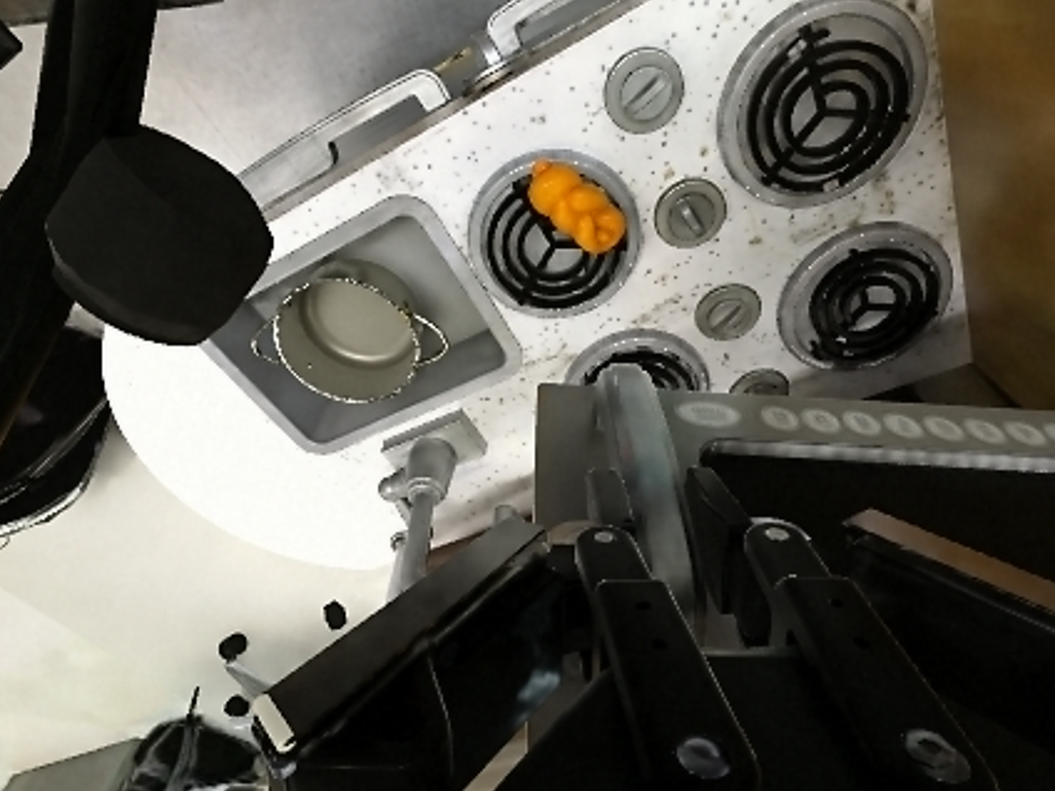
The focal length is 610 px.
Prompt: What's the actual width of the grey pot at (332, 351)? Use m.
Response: Around 0.14 m across.

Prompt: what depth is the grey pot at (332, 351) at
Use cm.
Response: 61 cm, roughly.

